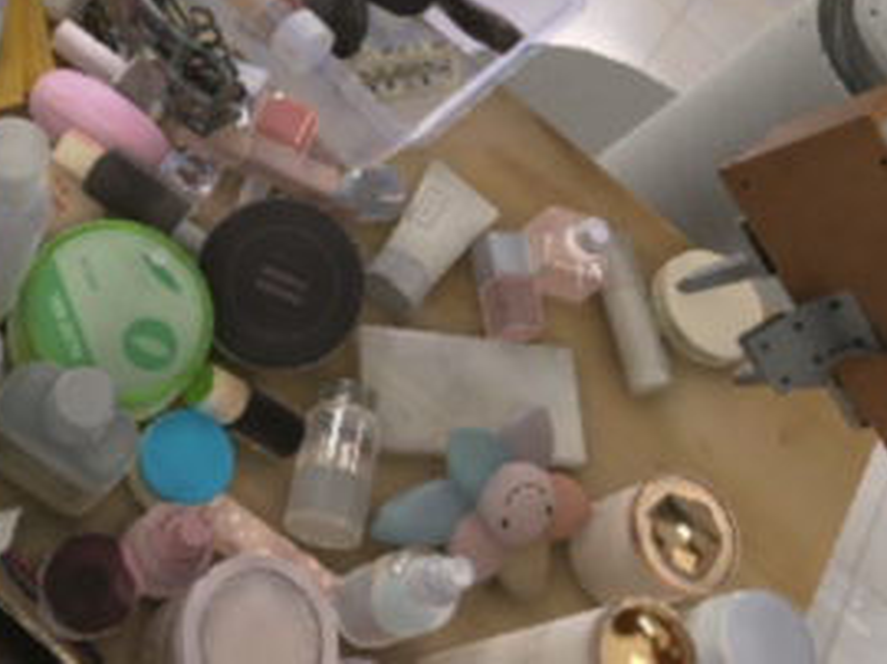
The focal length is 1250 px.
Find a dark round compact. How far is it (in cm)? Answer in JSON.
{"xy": [290, 267], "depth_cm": 67.1}
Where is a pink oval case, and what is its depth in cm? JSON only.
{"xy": [80, 103], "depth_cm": 67.9}
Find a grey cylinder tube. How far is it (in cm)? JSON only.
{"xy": [652, 363], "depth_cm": 74.4}
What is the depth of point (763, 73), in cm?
95.2
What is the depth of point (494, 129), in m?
0.81
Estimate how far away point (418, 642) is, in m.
0.65
